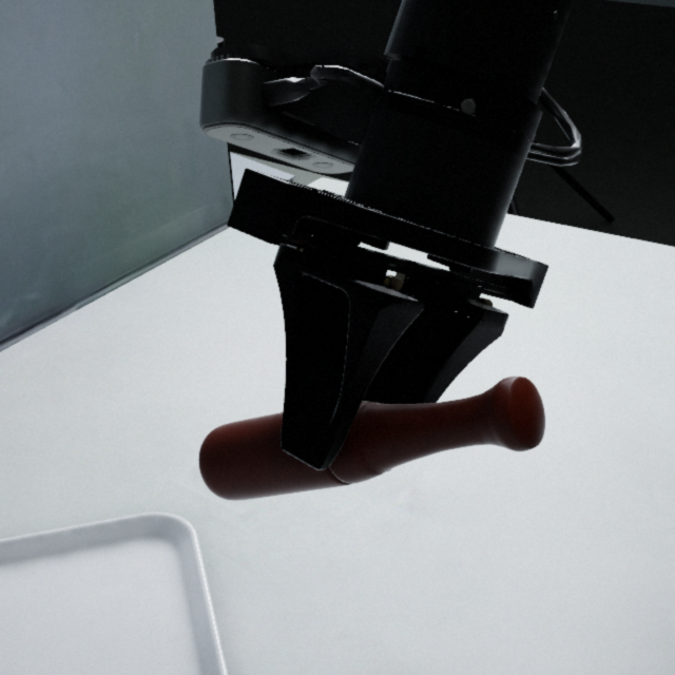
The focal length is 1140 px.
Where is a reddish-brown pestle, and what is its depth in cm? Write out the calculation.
Location: (244, 466)
Edges: (365, 400), (377, 475)
Size in pixels = √((377 − 365)² + (475 − 400)²) = 76 px
Real size ≈ 2.7 cm
Depth = focal length × real size ÷ size in pixels = 1140 × 2.7 ÷ 76 = 40.5 cm
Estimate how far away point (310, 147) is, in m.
0.442
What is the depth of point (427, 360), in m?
0.423
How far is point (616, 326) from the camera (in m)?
0.803
